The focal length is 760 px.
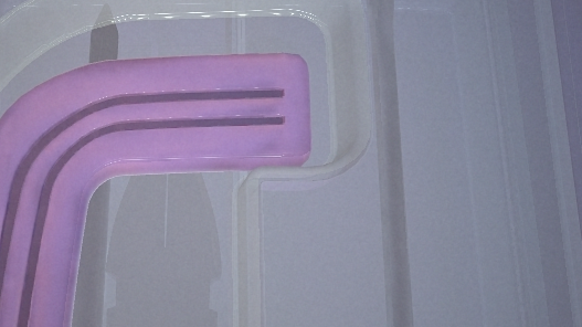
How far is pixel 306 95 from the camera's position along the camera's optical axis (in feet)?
0.395

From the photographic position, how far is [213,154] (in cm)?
11.5

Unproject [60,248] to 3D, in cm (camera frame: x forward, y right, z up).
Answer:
(10.7, -3.4, -1.2)

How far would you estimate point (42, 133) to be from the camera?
112mm

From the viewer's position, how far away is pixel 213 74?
4.67 inches

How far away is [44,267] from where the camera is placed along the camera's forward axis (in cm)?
10.6

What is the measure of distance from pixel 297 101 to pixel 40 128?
0.040 m

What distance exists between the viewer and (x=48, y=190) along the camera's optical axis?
0.110 m

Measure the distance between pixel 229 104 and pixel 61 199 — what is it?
0.097 feet

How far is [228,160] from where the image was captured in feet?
0.379

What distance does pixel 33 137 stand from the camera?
0.112 metres

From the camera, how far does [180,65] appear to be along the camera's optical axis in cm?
11.8

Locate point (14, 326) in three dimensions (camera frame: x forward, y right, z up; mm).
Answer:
(103, -39, -23)

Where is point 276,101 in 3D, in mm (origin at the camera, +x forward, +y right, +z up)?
(119, -2, 10)
